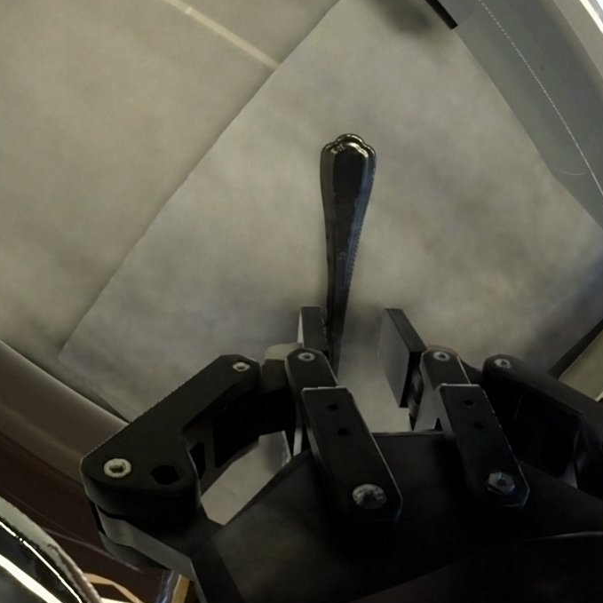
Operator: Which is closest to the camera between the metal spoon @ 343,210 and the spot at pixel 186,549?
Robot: The spot at pixel 186,549.
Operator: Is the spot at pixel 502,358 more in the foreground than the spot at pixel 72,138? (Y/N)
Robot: Y.
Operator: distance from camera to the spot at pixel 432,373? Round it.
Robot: 12cm.
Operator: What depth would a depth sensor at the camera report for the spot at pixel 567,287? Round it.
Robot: 17cm.
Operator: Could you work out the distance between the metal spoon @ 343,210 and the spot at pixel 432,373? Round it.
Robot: 7cm.
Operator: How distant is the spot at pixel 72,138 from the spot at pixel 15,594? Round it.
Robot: 16cm.
